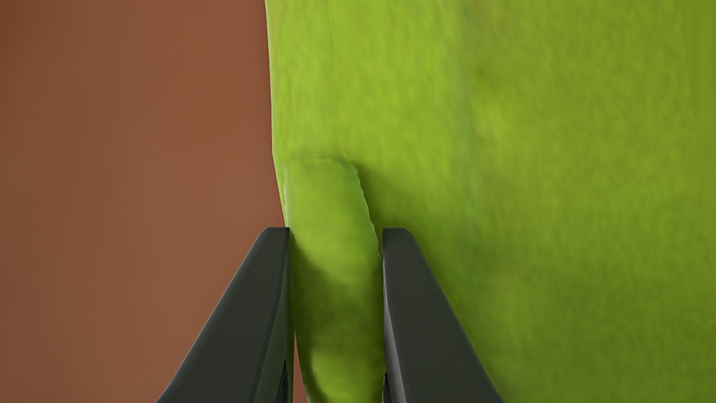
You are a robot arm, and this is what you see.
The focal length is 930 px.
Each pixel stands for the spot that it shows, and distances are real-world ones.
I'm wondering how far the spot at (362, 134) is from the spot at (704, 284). 48 mm
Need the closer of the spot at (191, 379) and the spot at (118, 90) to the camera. The spot at (191, 379)
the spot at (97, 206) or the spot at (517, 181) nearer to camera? The spot at (517, 181)
